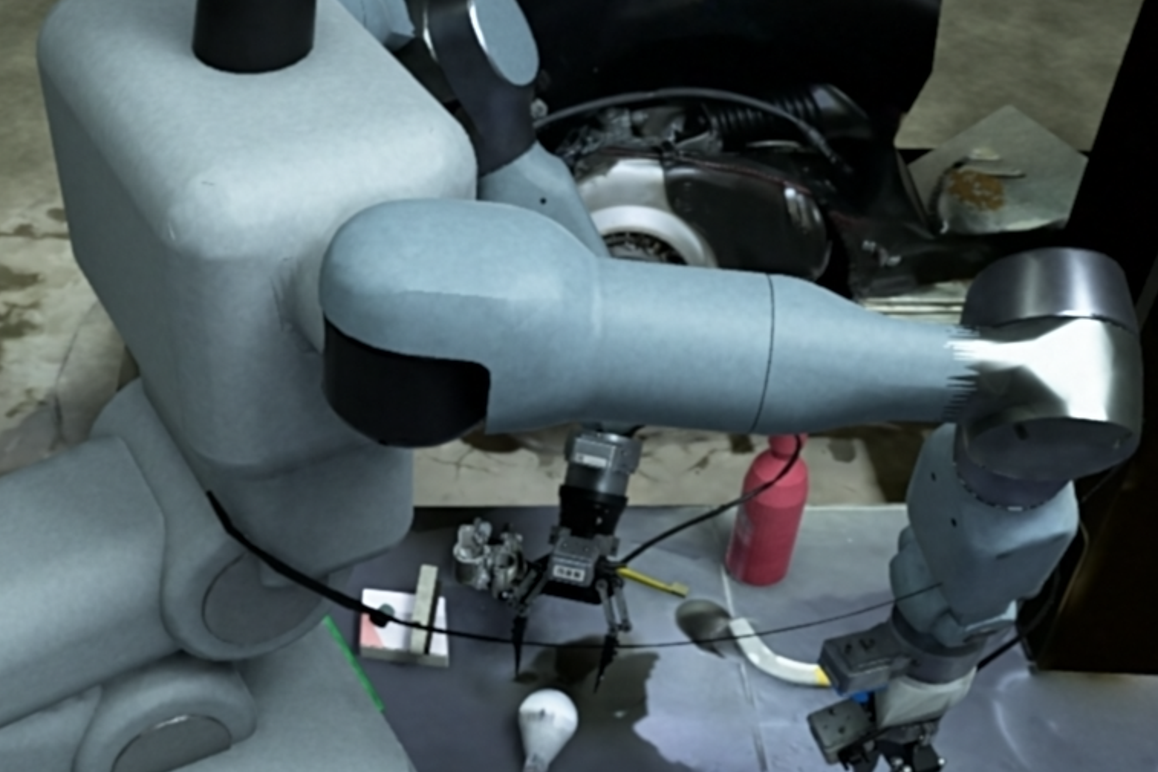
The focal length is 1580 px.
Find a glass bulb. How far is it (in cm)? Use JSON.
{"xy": [540, 734], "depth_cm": 154.0}
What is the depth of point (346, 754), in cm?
125.4
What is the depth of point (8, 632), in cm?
109.2
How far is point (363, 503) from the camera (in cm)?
111.8
